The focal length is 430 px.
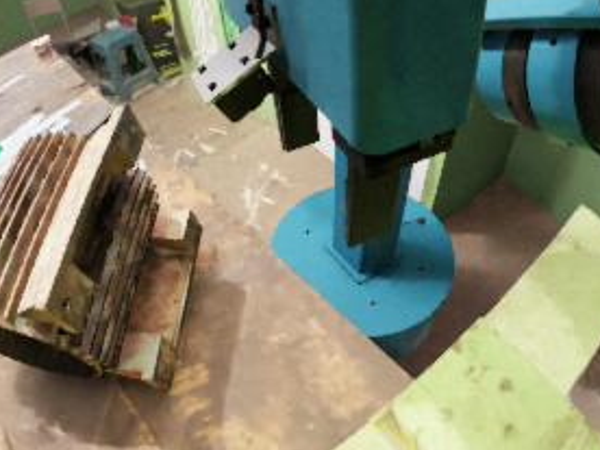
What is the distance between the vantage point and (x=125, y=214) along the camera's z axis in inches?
13.53

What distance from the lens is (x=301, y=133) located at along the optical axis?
25.1cm

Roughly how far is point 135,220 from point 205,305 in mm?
112

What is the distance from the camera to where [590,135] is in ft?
0.643

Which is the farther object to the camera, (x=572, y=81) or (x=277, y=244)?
(x=277, y=244)

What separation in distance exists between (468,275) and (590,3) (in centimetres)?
146.5

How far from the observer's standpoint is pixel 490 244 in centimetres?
159.7

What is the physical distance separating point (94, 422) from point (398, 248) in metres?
1.034

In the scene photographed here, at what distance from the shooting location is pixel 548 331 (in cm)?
32.5

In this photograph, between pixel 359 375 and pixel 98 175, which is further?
pixel 359 375

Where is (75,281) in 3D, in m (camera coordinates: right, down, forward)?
(-0.137, 0.035, 0.235)

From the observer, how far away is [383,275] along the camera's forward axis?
119.7 cm

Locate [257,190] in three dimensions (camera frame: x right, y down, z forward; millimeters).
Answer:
(-181, -149, 1827)

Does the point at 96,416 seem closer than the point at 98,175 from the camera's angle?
No

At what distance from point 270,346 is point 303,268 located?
0.844 m

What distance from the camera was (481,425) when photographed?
0.243m

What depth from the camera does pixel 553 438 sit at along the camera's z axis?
0.232 m

